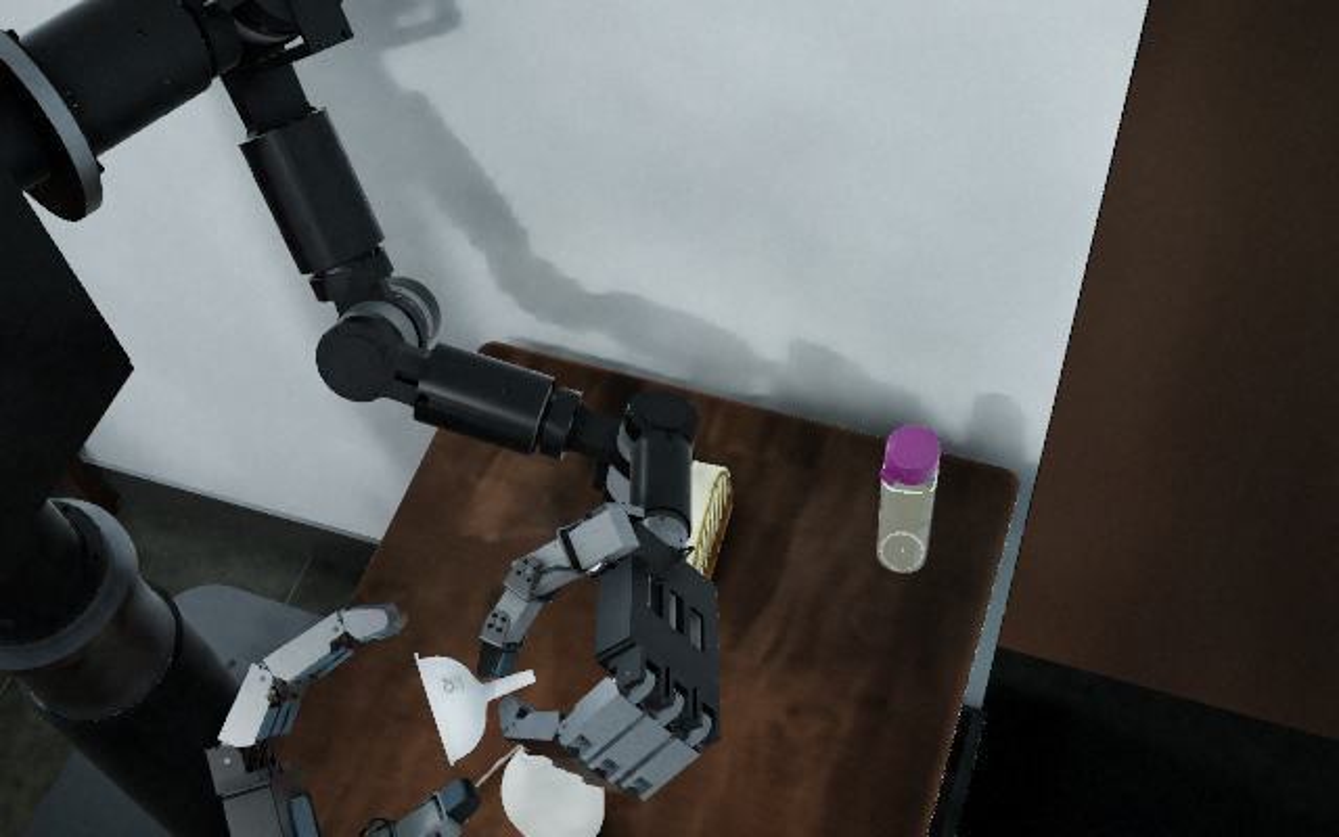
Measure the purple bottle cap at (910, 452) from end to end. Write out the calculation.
Physical size ≈ 5.4 cm
Edges: (910, 425), (910, 484)
Size in the image = 484 - 425 = 59 px
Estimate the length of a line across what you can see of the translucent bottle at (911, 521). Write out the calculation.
Physical size ≈ 4.8 cm
Edges: (879, 520), (930, 523)
Size in the image = √((930 - 879)² + (523 - 520)²) = 51 px
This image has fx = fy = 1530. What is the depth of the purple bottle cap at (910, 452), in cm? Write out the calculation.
Depth = focal length · physical size / size in the image = 1530 · 5.4 / 59 = 140.0 cm
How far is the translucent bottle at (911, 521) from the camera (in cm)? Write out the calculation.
Depth = focal length · physical size / size in the image = 1530 · 4.8 / 51 = 144.0 cm
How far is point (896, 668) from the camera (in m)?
1.467
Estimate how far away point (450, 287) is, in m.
1.721
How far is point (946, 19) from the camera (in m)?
1.165
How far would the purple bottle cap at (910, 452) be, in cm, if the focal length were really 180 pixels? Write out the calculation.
Depth = focal length · physical size / size in the image = 180 · 5.4 / 59 = 16.5 cm
